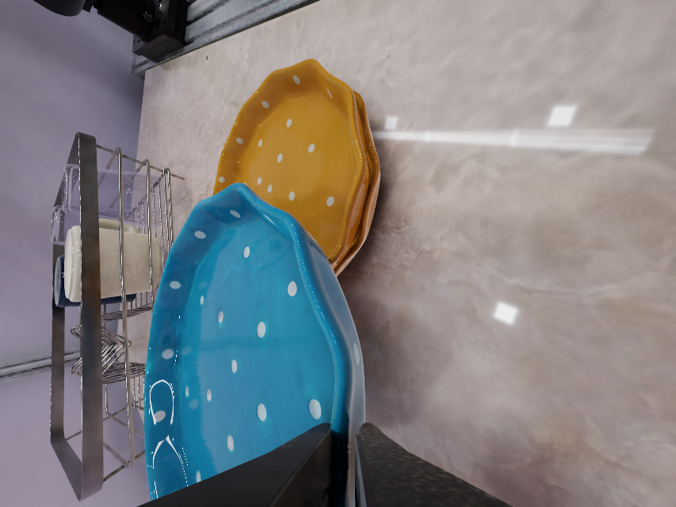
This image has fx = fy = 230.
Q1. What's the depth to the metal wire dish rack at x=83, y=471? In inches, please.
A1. The depth is 9.6 inches.

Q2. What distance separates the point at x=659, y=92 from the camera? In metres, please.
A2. 0.088 metres.

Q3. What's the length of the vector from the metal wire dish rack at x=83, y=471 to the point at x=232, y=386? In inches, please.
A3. approx 9.8 inches

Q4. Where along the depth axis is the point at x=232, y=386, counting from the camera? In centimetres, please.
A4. Maybe 13.4 centimetres.

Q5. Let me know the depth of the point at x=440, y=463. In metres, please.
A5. Maybe 0.143 metres.

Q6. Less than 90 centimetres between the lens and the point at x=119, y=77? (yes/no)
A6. Yes.

